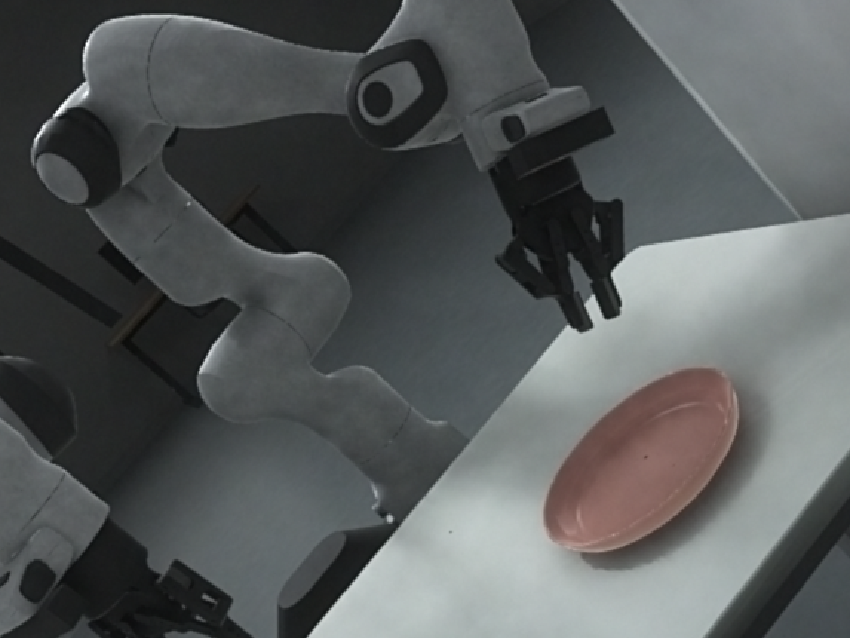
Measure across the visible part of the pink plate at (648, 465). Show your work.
Actual size: about 19.7 cm
Opposite edges: (561, 544), (727, 378)
Apparent size = sqrt((727 - 561)^2 + (544 - 378)^2) = 235 px
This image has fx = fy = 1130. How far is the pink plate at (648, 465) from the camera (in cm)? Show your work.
Depth = focal length * actual size / apparent size = 1130 * 19.7 / 235 = 94.7 cm
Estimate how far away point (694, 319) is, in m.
1.13
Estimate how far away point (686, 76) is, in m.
1.13
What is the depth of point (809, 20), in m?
0.96
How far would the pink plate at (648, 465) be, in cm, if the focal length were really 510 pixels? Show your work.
Depth = focal length * actual size / apparent size = 510 * 19.7 / 235 = 42.8 cm
